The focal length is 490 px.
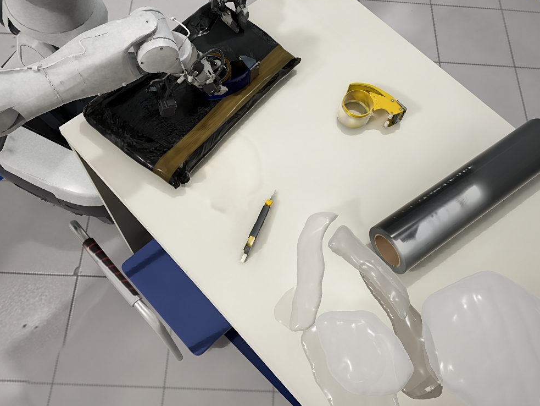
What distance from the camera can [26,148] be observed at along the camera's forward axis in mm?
1733

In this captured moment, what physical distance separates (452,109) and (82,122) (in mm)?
919

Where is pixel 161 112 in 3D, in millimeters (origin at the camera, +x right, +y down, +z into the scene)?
(-235, -196, 1068)

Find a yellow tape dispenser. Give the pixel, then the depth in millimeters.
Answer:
(390,105), 1185 millimeters

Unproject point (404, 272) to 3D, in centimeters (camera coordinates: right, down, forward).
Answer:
(27.7, 14.2, 101.3)

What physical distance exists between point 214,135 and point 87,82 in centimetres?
32.8

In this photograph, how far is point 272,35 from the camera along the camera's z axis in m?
1.315

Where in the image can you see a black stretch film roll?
[397, 230]

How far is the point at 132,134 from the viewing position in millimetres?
1102

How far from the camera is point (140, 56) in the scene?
0.879 m

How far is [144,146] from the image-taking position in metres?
1.092

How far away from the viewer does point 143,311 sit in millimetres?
1143

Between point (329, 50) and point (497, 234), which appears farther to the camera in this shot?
point (329, 50)

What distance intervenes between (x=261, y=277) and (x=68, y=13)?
0.812 m

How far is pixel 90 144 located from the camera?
3.748 ft

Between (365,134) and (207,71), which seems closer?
(207,71)

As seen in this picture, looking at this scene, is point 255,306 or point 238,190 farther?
point 238,190

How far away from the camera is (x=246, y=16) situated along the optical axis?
1.209 metres

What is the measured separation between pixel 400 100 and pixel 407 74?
8.8 centimetres

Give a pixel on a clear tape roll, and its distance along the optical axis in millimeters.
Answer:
(352, 122), 1192 millimeters

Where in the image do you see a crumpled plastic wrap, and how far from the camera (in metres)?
(367, 363), 0.910 metres
